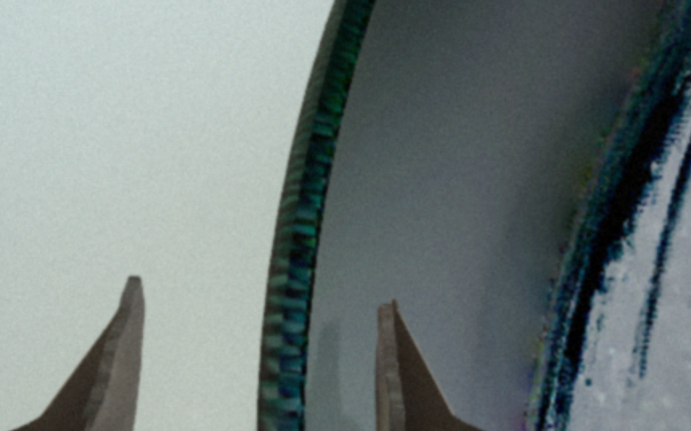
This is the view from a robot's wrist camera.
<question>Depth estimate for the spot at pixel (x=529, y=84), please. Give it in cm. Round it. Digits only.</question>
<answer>24</answer>
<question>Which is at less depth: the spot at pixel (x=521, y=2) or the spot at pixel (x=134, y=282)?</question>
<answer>spot at pixel (x=134, y=282)</answer>
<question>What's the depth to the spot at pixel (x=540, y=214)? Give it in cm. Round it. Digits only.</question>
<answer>25</answer>
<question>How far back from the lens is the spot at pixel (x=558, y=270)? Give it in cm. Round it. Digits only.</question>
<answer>25</answer>
